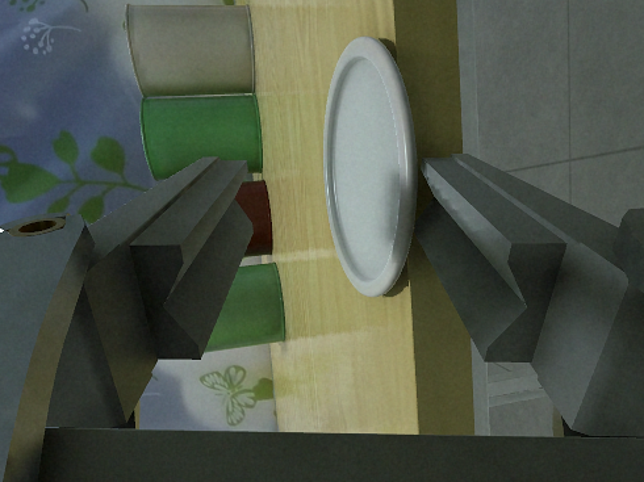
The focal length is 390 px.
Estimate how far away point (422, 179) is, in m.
0.118
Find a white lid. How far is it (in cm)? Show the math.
Position in the image: (373, 142)
Opposite edges: (370, 36), (370, 296)
Size in pixels = 296 - 36 = 260 px
Actual size ≈ 8.0 cm
Distance = focal length * actual size / size in pixels = 390 * 8.0 / 260 = 12.0 cm
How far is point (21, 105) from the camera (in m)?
0.605
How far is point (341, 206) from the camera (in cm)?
17.3
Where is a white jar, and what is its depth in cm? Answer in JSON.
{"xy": [199, 36], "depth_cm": 45.2}
